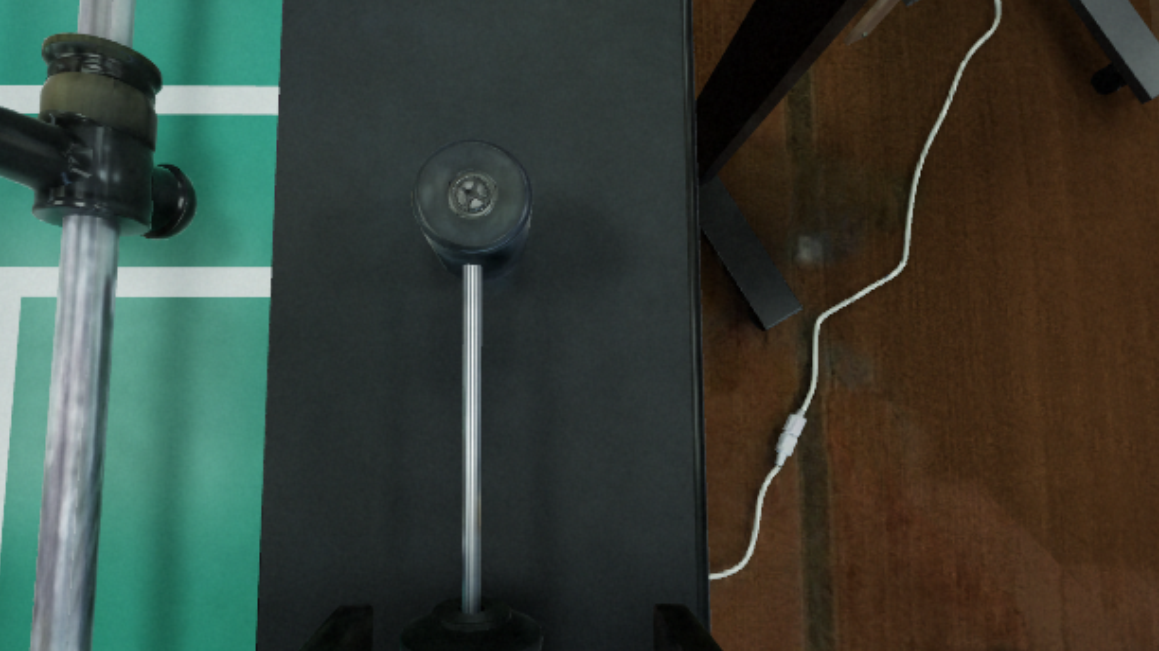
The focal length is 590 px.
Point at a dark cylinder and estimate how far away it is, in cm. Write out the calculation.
Location: (480, 214)
Endpoints: (471, 138), (471, 615)
Size in pixels = 615 - 138 = 477 px
Physical size ≈ 10.4 cm
Depth = focal length · physical size / size in pixels = 590 · 10.4 / 477 = 12.9 cm
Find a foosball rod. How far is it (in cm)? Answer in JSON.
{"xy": [89, 184], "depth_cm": 18.6}
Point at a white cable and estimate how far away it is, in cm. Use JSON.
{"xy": [796, 422], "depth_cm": 99.0}
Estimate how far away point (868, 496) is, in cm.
100.0
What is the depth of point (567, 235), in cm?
16.0
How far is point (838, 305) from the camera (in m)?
1.022
